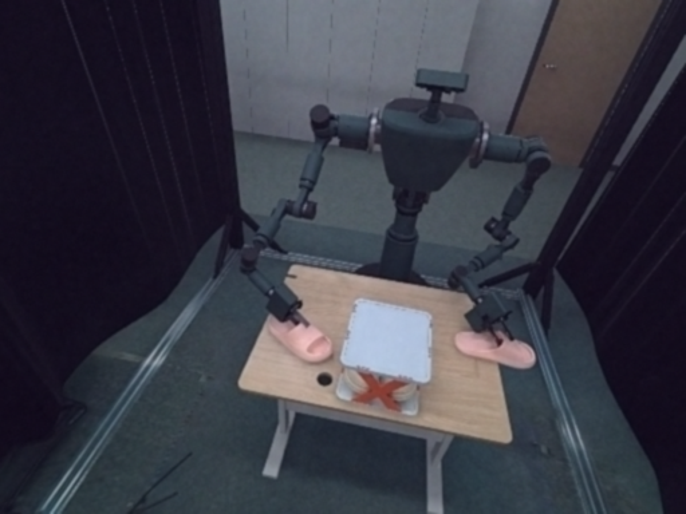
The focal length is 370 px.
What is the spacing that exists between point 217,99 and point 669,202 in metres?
2.412

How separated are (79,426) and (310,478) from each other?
1.015m

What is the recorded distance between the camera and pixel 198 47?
2.145 metres

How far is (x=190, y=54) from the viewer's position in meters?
2.058

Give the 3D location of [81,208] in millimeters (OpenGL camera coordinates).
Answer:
(-1120, 209, -1565)

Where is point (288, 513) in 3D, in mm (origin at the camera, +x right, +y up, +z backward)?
(-205, -970, -1384)

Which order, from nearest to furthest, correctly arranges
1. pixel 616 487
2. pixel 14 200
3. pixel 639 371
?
pixel 14 200 → pixel 616 487 → pixel 639 371

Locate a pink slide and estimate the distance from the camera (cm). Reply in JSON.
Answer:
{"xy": [302, 340], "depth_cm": 116.8}

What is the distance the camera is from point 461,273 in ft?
4.357

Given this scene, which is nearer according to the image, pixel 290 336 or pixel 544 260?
pixel 290 336

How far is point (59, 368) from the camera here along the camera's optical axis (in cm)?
166.8

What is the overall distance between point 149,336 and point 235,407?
26.12 inches

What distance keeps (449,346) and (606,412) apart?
3.929 ft

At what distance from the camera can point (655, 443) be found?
160.4cm

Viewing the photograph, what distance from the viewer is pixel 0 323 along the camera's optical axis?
130.6 centimetres

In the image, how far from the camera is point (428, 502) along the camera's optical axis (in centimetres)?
143.0

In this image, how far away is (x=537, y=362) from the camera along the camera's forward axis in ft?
6.727

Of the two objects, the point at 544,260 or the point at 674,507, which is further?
the point at 544,260
